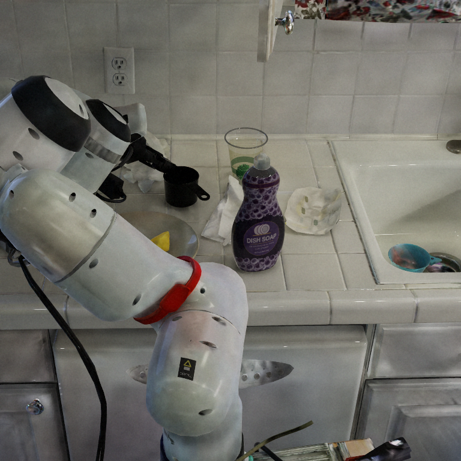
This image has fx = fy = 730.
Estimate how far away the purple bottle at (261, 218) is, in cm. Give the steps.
Physical size ≈ 9.1 cm
Endpoints: (234, 218), (283, 218)
Apparent size = 283 - 234 = 49 px
Depth = focal length · physical size / apparent size = 730 · 9.1 / 49 = 135.6 cm
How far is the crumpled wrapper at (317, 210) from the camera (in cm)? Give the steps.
Physical size ≈ 11.5 cm
Endpoints: (286, 209), (340, 211)
Apparent size = √((340 - 286)² + (211 - 209)²) = 54 px
Depth = focal length · physical size / apparent size = 730 · 11.5 / 54 = 155.5 cm
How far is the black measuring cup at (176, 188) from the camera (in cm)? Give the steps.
Physical size ≈ 7.7 cm
Endpoints: (164, 193), (198, 181)
Apparent size = √((198 - 164)² + (193 - 181)²) = 36 px
Depth = focal length · physical size / apparent size = 730 · 7.7 / 36 = 156.1 cm
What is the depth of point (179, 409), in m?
0.805
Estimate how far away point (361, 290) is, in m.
1.337
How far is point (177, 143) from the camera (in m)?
1.780
